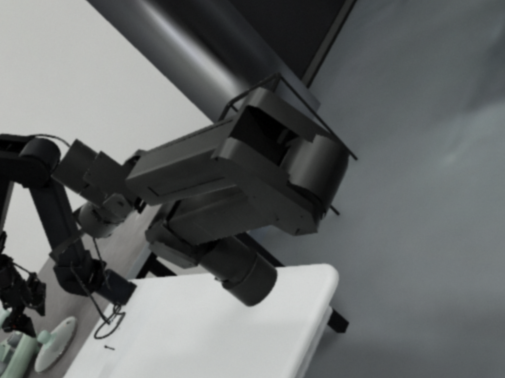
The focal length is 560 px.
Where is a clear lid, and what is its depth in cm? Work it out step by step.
Pixel: (44, 363)
Edge pixels: (34, 368), (73, 316)
Span in the image = √((73 − 34)² + (368 − 316)²) = 65 px
True span ≈ 15.1 cm
Distance from the camera = focal length × true span ÷ span in the image = 560 × 15.1 ÷ 65 = 130.1 cm
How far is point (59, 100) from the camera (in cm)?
205.3
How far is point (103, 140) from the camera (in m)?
2.142
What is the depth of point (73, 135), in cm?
207.5
